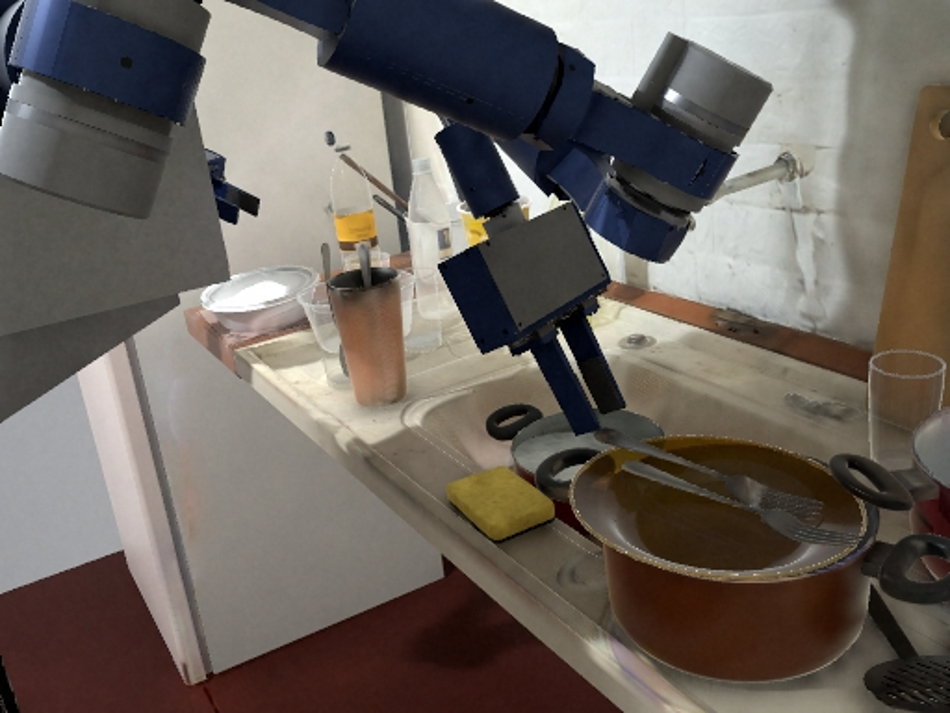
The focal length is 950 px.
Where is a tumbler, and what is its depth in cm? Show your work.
Location: (364, 324)
Edges: (339, 339), (404, 335)
Size in the image = √((404 − 339)² + (339 − 335)²) = 65 px
Real size ≈ 8.2 cm
Depth = focal length × real size / size in the image = 950 × 8.2 / 65 = 119.8 cm
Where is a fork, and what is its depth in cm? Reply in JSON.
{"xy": [739, 485], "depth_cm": 76.0}
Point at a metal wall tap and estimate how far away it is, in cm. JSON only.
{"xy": [782, 168], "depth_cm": 112.8}
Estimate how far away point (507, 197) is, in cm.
78.9
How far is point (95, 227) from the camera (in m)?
0.68
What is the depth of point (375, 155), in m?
1.93
